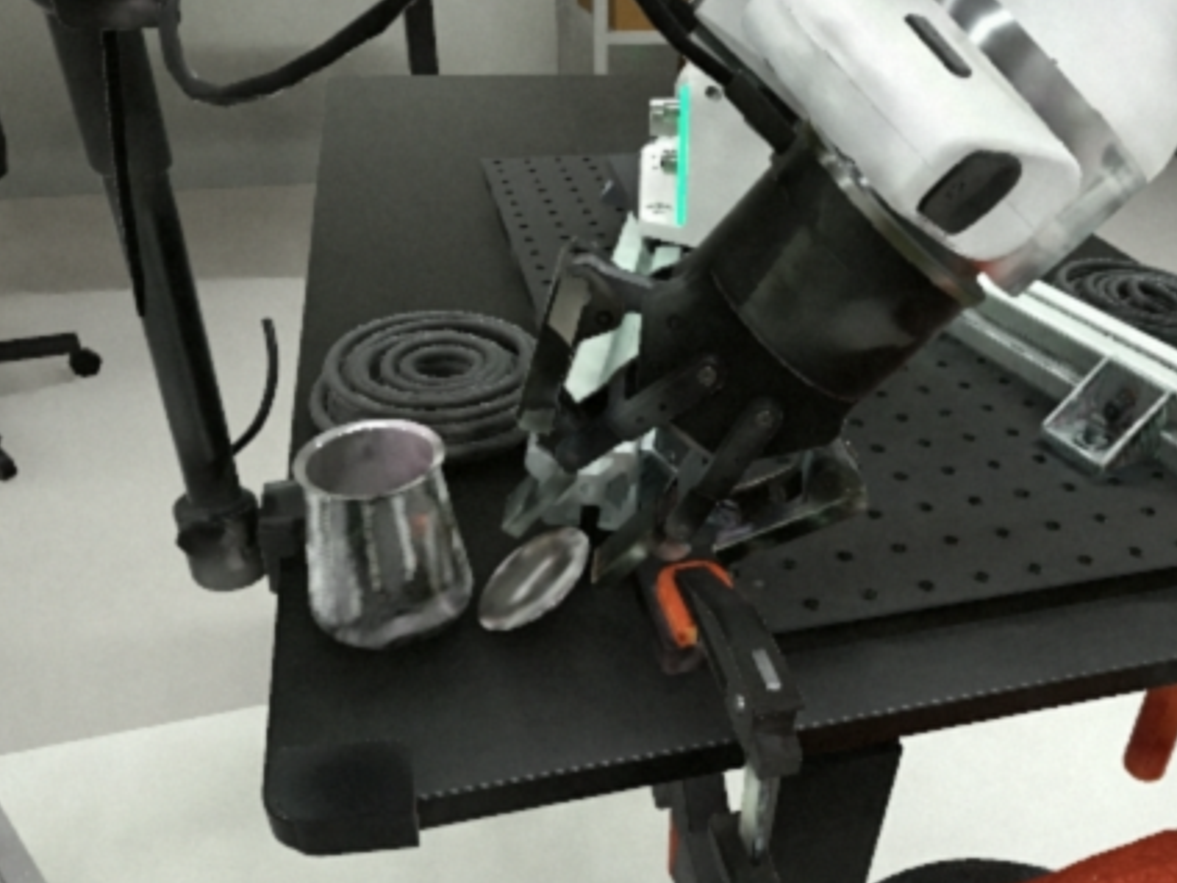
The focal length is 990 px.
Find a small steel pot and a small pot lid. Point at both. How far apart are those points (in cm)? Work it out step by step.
Small steel pot: at (373, 490), depth ≈ 39.6 cm
Small pot lid: at (539, 576), depth ≈ 39.1 cm
Gap in the image plane ≈ 7.6 cm
Depth gap = 39.6 - 39.1 = 0.5 cm
Distance = √(gap in the image plane² + depth gap²) = √(7.6² + 0.5²) = 7.6 cm
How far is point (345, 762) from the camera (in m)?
0.329
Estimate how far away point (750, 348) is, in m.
0.317
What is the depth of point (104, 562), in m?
1.557
